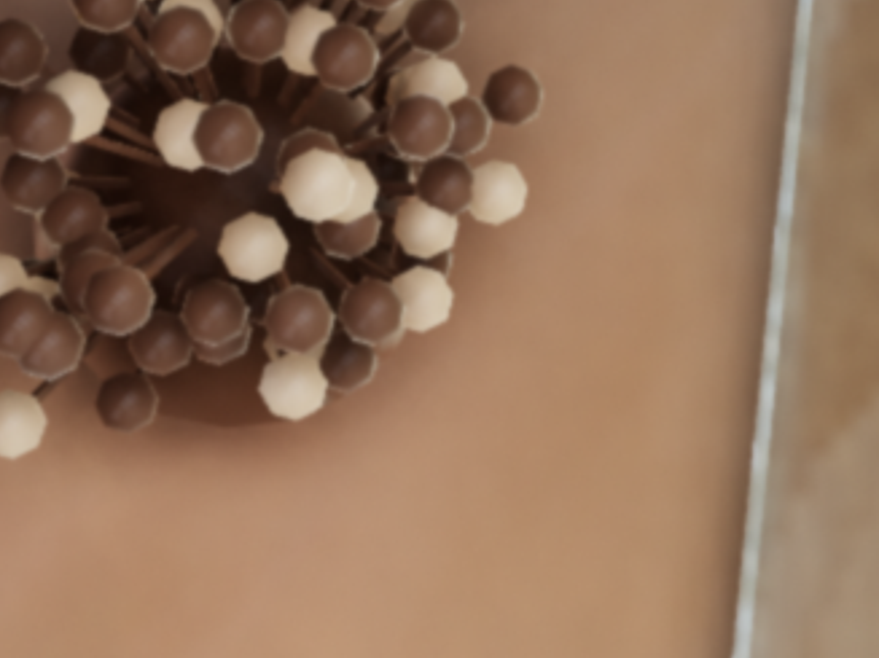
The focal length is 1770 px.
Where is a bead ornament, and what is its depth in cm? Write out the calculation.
Position in the image: (272, 302)
Edges: (8, 158), (542, 86)
Size in the image = sqrt((542 - 8)^2 + (158 - 86)^2) = 539 px
True size: about 6.1 cm
Distance = focal length * true size / size in the image = 1770 * 6.1 / 539 = 20.0 cm
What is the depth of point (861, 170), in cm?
21.8
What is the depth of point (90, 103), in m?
0.184
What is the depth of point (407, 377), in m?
0.232
